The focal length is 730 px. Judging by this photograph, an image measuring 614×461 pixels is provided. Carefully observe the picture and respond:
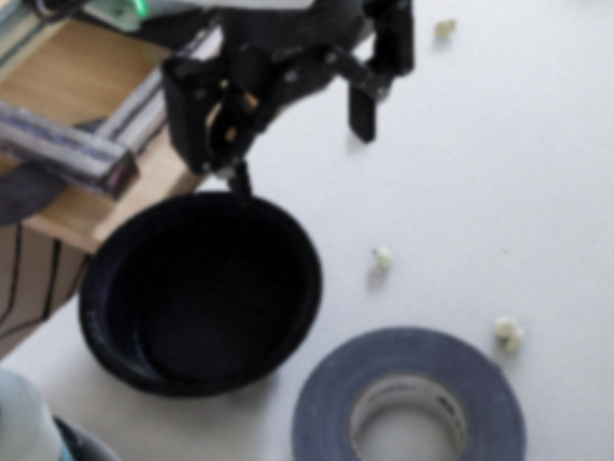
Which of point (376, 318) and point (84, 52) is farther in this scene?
point (84, 52)

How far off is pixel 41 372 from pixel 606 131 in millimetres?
539

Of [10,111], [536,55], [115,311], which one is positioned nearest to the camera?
[115,311]

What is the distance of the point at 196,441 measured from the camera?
52.7cm

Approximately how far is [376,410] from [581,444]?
14.7 centimetres

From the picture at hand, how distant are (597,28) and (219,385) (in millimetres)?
558

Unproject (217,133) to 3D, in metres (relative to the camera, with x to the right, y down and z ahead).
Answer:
(-0.050, -0.054, 0.419)

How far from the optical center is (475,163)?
671mm

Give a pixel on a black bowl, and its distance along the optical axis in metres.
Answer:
(165,333), 0.579 metres

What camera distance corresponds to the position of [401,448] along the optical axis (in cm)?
51.1

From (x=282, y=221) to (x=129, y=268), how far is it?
12.8cm

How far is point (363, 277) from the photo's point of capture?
603 millimetres

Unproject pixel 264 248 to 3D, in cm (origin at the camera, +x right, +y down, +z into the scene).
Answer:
(-3.5, 1.5, 60.6)

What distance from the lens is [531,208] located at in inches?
24.96

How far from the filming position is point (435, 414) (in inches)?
20.64

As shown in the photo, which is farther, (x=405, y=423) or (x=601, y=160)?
(x=601, y=160)

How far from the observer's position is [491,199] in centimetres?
64.4

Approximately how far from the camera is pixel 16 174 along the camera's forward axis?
675 millimetres
